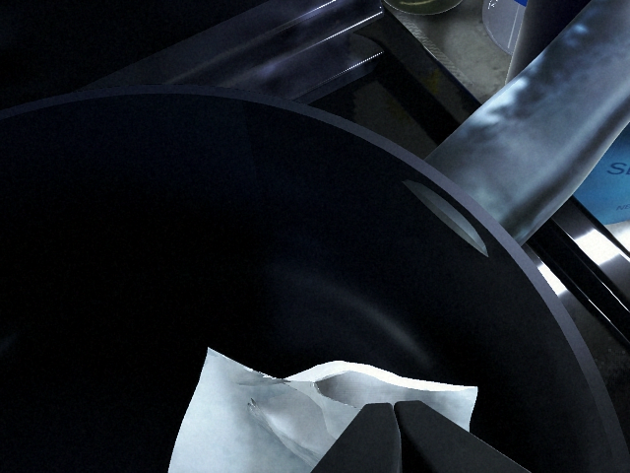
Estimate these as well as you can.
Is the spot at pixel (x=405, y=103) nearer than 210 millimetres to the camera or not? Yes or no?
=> No
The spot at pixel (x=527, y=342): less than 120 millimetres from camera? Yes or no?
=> No
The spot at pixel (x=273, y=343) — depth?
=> About 227 millimetres
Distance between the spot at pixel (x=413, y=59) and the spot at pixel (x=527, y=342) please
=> About 169 millimetres
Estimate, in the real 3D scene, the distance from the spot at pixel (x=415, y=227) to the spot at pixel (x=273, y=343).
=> About 71 millimetres
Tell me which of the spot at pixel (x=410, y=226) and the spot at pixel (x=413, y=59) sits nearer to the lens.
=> The spot at pixel (x=410, y=226)
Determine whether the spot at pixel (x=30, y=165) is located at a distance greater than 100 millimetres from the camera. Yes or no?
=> Yes
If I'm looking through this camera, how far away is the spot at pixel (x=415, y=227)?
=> About 179 millimetres
